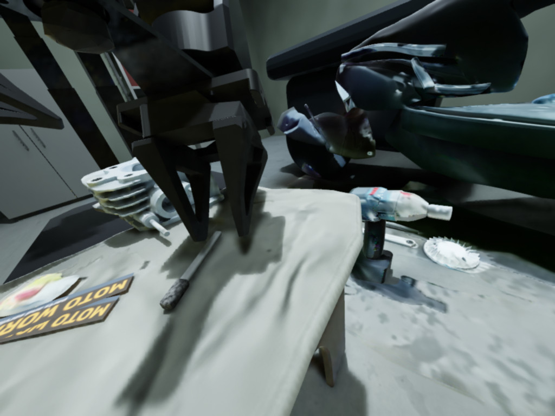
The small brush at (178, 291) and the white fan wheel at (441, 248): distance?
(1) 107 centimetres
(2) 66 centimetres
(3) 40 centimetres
(2)
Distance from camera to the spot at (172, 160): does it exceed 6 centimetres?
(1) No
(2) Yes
(2)
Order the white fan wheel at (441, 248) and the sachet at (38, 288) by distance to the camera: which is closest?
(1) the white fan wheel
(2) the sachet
(2)
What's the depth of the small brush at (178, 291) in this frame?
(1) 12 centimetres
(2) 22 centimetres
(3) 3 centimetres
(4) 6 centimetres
(1)
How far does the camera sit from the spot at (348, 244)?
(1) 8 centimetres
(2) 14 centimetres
(2)
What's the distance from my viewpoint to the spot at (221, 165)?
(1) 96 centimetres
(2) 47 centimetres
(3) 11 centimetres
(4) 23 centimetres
(3)
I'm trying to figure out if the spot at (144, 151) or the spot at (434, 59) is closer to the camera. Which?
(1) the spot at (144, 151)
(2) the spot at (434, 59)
(1)
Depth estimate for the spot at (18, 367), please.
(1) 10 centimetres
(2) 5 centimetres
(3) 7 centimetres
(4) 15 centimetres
(1)
